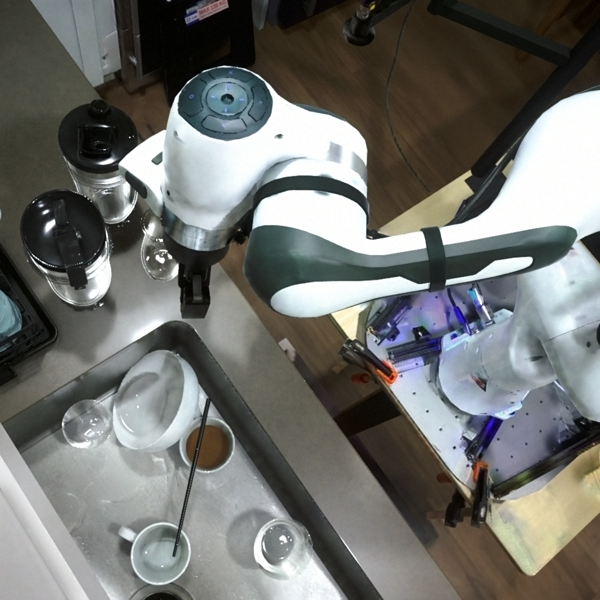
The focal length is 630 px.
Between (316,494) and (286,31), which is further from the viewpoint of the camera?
(286,31)

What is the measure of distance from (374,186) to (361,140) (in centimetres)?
165.3

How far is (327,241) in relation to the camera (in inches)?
19.12

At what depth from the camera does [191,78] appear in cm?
208.1

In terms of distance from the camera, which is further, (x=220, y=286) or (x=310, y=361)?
(x=310, y=361)

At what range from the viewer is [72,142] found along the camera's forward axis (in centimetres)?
79.0

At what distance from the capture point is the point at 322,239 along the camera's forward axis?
485mm

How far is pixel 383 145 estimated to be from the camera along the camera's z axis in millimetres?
2233

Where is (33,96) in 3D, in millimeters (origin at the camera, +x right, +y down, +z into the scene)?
(-431, -328, 1026)

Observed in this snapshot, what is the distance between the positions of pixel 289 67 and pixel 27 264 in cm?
157.7

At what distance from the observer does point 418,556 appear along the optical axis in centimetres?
91.3

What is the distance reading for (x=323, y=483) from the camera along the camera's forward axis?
3.019 feet

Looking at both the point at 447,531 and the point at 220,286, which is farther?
the point at 447,531

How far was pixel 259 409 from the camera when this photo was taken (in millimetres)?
936

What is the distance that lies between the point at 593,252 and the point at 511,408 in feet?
1.523

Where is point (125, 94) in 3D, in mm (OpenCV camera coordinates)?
(-578, -681, 2100)

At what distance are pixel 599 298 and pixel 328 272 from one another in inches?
19.64
